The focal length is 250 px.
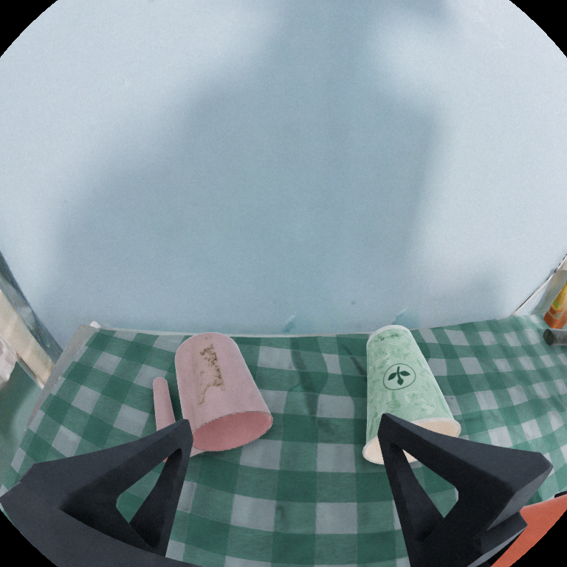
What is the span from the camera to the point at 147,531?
1.96 inches

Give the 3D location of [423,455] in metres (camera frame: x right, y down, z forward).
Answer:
(0.046, 0.057, 0.060)

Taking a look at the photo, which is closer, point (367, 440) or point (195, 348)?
point (367, 440)

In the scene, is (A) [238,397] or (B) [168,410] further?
(B) [168,410]

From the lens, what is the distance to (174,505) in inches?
2.63

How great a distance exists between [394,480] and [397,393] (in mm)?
118

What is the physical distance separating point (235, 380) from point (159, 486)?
0.123m

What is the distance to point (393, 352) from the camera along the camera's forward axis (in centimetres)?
22.6

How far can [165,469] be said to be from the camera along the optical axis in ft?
0.251

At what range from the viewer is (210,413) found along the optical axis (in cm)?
16.1

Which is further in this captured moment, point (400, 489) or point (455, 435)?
point (455, 435)

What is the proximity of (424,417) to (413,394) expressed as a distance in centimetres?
2.6

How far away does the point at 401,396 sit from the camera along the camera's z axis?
0.574ft

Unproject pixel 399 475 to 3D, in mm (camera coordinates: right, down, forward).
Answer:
(47, 77, 72)

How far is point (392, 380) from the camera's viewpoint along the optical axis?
7.71 inches

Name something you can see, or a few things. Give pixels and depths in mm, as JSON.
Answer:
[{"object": "pink cup", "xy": [234, 404], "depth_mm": 168}]

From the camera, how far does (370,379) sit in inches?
8.95

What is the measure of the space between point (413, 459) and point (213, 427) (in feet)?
0.659
